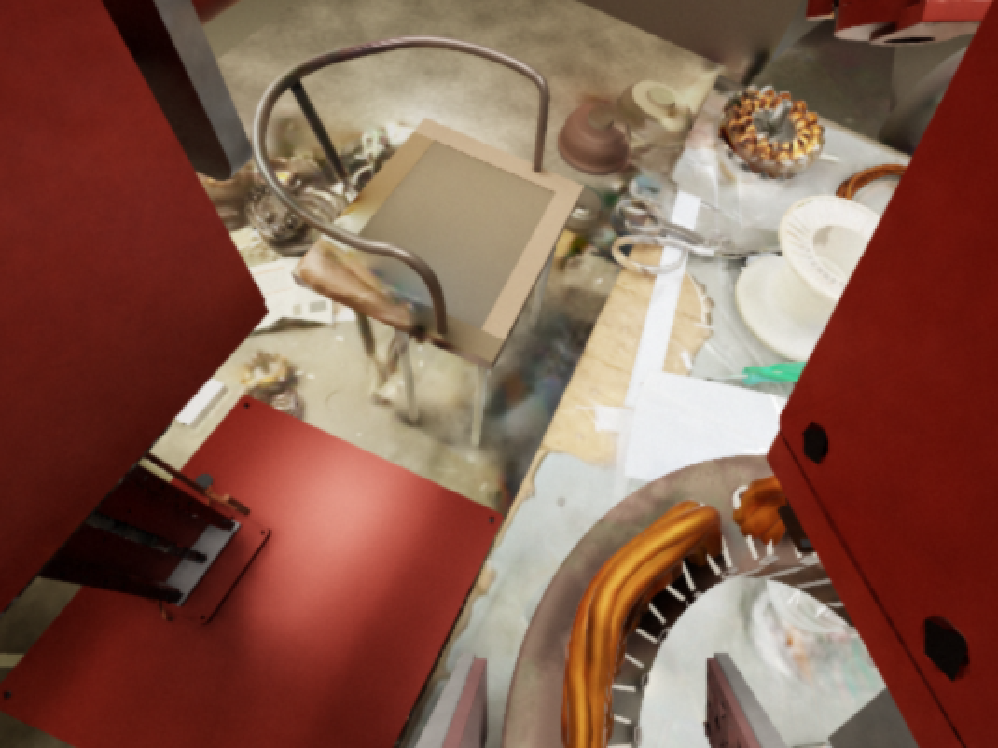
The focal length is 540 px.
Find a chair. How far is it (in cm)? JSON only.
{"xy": [428, 232], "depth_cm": 97.7}
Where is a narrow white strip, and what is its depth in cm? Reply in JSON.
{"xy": [648, 342], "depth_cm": 52.7}
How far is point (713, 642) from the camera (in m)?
0.42
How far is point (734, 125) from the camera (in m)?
0.65
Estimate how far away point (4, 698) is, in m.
0.79
